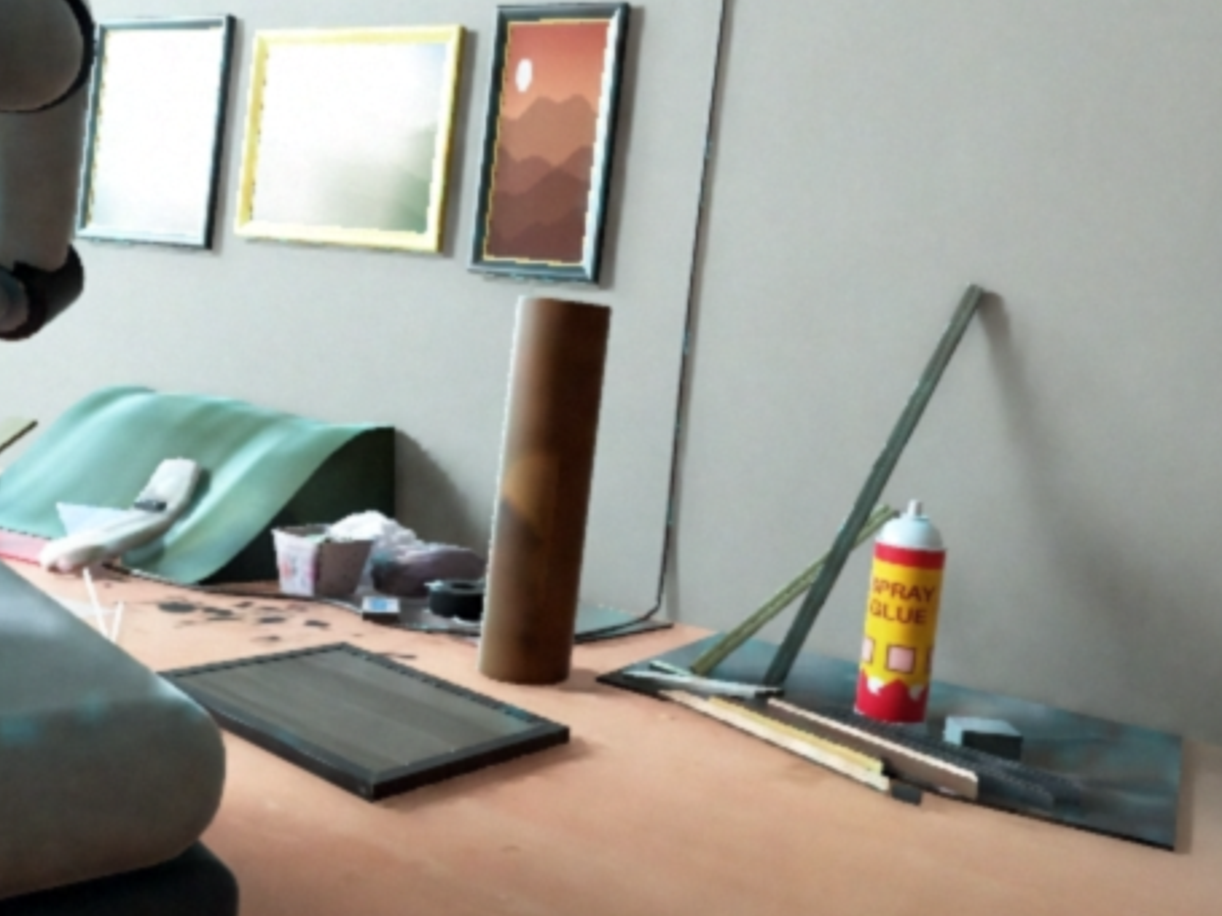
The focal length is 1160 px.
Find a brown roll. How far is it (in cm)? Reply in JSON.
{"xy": [527, 460], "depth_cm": 134.0}
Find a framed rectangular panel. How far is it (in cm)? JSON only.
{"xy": [355, 691], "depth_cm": 120.7}
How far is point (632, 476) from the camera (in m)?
1.80
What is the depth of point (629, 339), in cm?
180.4
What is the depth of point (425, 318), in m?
1.98
